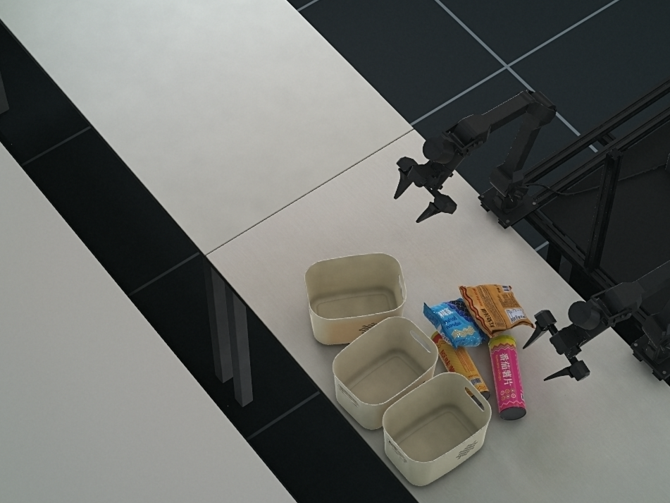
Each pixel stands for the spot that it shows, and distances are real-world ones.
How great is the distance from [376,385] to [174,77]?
1158mm

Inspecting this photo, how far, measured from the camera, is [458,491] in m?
4.364

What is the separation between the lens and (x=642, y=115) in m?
5.987

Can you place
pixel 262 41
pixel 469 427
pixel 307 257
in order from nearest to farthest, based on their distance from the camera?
1. pixel 469 427
2. pixel 307 257
3. pixel 262 41

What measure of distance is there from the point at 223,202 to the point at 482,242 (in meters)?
0.709

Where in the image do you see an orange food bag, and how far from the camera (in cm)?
(494, 310), 453.6 cm

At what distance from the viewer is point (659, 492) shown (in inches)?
171.71

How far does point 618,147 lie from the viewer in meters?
4.936

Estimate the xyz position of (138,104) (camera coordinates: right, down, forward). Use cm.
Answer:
(-55.4, -41.3, 505.0)

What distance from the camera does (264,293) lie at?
184.64 inches

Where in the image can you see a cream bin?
[455, 415]

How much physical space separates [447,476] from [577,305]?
0.569 metres

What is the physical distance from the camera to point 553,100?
237.12 inches

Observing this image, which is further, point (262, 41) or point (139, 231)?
point (139, 231)

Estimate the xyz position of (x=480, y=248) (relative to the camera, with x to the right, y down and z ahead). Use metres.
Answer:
(0.389, -0.008, 4.770)

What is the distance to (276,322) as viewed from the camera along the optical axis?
15.220ft

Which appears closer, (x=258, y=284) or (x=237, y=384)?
(x=258, y=284)

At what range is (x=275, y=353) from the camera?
5462mm

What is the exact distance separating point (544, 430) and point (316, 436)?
40.37 inches

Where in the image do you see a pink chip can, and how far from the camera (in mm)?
(504, 348), 4515 mm
